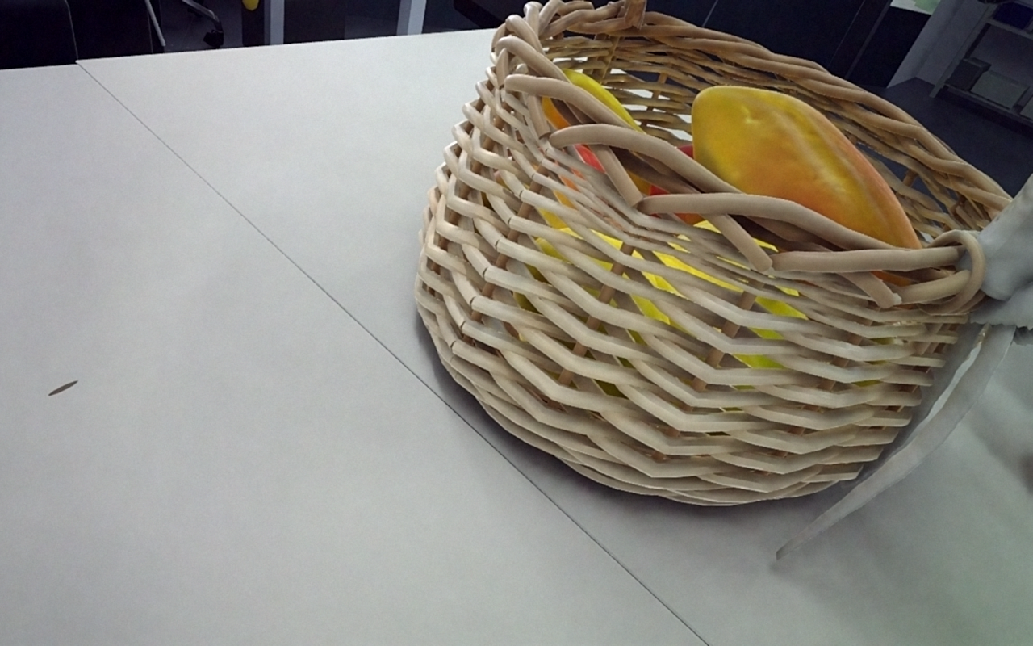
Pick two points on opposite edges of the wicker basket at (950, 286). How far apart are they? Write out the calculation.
Actual span: about 17.1 cm
Edges: (444, 158), (983, 392)
Span in the image = sqrt((983 - 444)^2 + (392 - 158)^2) = 588 px
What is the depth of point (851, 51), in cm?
127.8
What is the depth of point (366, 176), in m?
0.335
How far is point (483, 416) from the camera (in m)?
0.231
